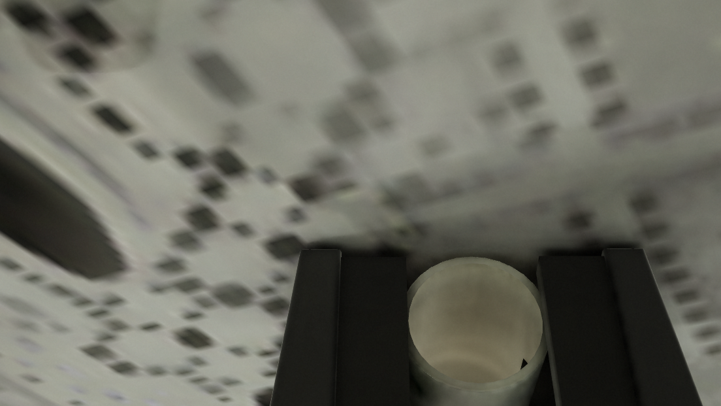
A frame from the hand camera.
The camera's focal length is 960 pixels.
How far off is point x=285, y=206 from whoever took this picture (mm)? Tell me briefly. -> 106 mm.
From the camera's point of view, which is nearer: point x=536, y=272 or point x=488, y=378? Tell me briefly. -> Point x=536, y=272.
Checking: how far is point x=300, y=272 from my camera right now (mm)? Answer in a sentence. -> It's roughly 109 mm from the lens.
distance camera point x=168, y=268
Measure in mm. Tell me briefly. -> 117 mm from the camera.
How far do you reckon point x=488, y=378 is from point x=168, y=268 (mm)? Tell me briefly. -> About 49 mm apart.
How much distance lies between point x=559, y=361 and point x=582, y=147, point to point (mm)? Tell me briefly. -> Around 22 mm.
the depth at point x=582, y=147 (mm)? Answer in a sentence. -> I'd estimate 97 mm.
